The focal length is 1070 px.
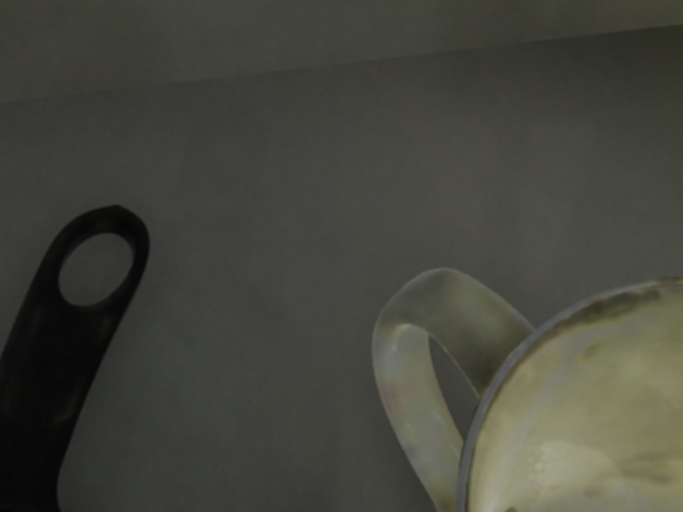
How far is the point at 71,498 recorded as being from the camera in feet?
0.84

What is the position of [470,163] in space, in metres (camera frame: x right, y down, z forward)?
(0.039, -0.028, 0.316)

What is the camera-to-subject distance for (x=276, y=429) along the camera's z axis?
0.27m

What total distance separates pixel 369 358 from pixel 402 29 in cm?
11.0

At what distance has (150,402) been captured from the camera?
10.59 inches

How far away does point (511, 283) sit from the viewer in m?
0.29

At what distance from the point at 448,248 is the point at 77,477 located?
0.370ft

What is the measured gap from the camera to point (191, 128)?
0.32 metres

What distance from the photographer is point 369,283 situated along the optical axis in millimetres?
291

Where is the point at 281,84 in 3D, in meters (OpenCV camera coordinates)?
(-0.018, -0.053, 0.329)

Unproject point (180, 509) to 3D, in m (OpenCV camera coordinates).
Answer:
(-0.037, 0.058, 0.254)

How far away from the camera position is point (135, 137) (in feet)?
1.03

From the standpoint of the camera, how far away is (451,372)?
0.28 metres

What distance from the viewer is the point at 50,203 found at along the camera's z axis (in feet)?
0.98
